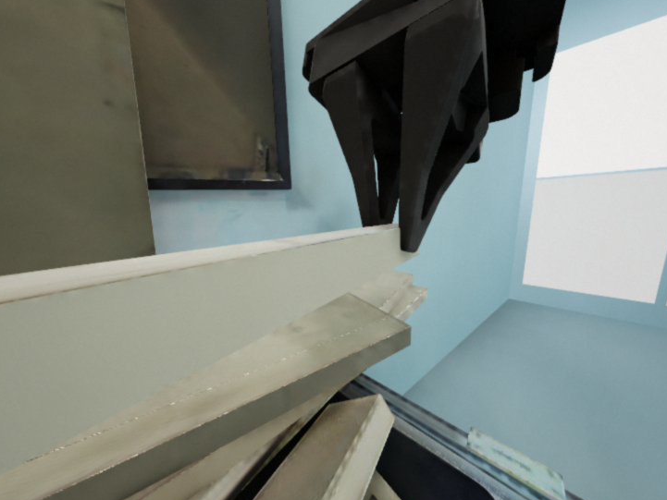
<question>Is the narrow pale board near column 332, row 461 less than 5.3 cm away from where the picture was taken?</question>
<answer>No</answer>
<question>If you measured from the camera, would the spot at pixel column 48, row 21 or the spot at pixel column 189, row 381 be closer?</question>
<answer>spot at pixel column 189, row 381</answer>
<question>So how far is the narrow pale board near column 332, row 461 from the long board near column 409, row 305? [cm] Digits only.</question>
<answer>23.1</answer>
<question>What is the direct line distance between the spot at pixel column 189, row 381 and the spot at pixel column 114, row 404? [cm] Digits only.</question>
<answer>11.1</answer>
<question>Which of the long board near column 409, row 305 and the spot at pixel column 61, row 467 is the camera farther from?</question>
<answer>long board near column 409, row 305</answer>
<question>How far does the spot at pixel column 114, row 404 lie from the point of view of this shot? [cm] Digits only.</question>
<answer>2.5</answer>
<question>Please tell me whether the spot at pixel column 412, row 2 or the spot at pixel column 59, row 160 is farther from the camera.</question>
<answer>spot at pixel column 59, row 160</answer>
